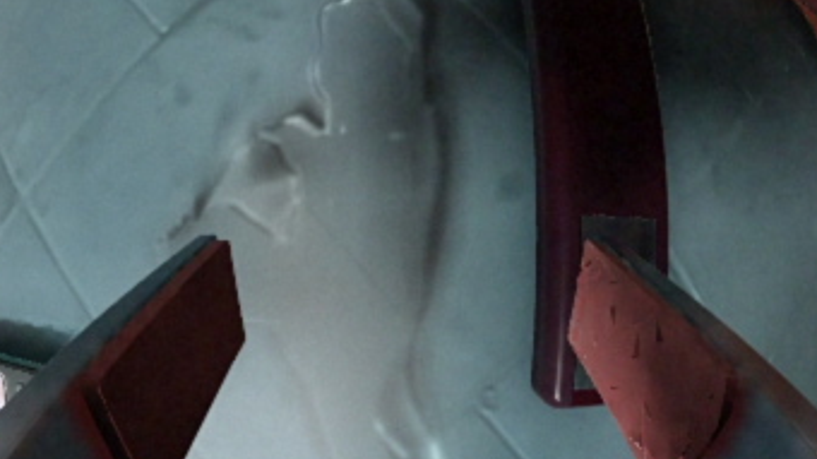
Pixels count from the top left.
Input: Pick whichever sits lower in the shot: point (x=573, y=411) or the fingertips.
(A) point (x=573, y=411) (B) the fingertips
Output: A
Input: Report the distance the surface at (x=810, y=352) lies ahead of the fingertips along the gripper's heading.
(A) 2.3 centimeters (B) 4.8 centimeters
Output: B
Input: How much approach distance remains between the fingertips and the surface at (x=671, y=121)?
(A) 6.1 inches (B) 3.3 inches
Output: B
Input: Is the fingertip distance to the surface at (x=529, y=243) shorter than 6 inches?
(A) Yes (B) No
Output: A
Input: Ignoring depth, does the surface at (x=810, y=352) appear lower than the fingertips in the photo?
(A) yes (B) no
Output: A
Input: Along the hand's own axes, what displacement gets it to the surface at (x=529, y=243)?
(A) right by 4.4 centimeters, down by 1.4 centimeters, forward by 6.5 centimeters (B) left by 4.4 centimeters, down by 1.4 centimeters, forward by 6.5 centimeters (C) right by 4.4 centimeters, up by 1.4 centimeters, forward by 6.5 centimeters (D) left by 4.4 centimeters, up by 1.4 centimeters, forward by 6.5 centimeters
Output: A
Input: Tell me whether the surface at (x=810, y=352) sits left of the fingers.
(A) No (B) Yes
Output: A
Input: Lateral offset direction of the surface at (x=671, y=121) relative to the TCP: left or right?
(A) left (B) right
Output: B
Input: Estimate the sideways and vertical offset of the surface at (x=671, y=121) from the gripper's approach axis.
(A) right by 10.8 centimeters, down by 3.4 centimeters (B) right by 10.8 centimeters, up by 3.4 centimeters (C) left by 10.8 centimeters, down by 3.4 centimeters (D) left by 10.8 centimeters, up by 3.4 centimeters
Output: B
